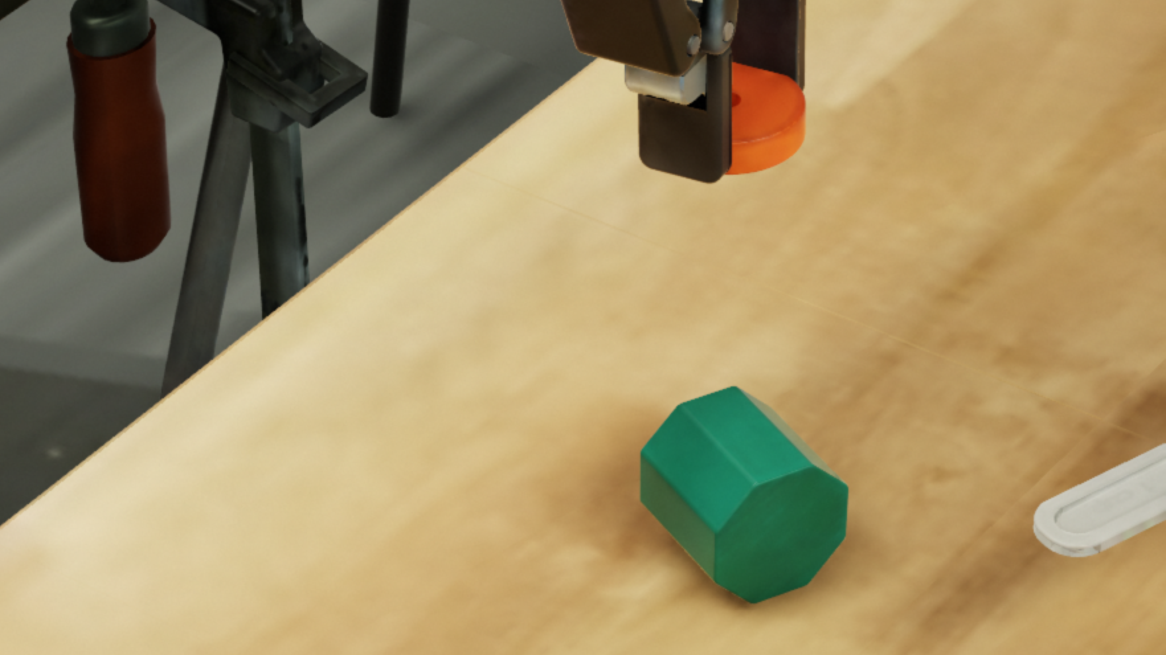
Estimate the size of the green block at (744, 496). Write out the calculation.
Real span: about 5.3 cm
Edges: (667, 419), (819, 571)
Apparent span = sqrt((819 - 667)^2 + (571 - 419)^2) = 215 px
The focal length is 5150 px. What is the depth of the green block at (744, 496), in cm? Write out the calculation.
Distance from the camera = focal length * real span / apparent span = 5150 * 5.3 / 215 = 127.0 cm
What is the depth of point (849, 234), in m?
1.383
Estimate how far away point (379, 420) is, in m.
1.323
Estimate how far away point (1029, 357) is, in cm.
133.6
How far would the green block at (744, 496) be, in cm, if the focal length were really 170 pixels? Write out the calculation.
Distance from the camera = focal length * real span / apparent span = 170 * 5.3 / 215 = 4.2 cm
